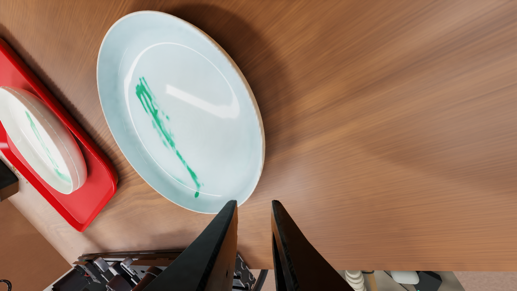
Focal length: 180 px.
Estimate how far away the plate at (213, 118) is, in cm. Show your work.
Actual size ≈ 18.2 cm
Edges: (119, 19), (242, 203)
Size in the image = √((242 - 119)² + (203 - 19)²) = 221 px
Distance from the camera = focal length × actual size / size in the image = 180 × 18.2 / 221 = 14.8 cm
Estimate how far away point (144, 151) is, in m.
0.220
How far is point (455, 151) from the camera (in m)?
0.107
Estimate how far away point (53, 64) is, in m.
0.234
